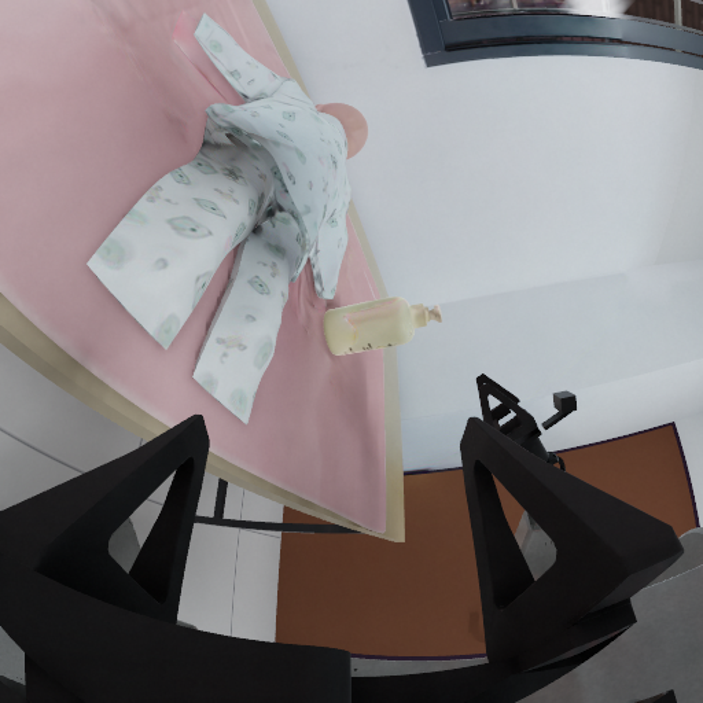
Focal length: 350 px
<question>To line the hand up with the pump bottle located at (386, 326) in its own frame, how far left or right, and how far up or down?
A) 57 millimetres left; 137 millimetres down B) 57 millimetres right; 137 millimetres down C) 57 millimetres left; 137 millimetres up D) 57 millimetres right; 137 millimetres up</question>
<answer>B</answer>
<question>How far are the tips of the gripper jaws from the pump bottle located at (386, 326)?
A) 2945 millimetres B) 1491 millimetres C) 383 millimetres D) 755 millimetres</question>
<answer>C</answer>
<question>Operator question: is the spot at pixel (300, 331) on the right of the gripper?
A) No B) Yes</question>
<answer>A</answer>
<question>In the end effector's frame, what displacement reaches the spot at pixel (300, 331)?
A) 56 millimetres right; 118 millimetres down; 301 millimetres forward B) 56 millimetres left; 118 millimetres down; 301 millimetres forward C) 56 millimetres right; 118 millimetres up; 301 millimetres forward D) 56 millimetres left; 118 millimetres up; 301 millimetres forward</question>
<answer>B</answer>
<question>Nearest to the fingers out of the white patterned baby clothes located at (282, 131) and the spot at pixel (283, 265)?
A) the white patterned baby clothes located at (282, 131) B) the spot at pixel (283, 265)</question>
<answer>B</answer>
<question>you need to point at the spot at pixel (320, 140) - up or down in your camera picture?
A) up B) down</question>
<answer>A</answer>
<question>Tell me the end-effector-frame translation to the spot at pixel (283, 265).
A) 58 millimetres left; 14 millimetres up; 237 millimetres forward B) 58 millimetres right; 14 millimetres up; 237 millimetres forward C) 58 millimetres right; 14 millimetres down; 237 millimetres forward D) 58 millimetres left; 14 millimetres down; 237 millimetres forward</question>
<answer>D</answer>
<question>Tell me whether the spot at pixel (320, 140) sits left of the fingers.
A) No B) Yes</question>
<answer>B</answer>
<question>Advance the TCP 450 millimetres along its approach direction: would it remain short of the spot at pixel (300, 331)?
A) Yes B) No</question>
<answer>B</answer>
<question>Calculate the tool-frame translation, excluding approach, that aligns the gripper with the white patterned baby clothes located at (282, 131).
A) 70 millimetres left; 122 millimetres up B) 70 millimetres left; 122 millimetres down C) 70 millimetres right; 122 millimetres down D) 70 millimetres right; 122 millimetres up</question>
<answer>A</answer>
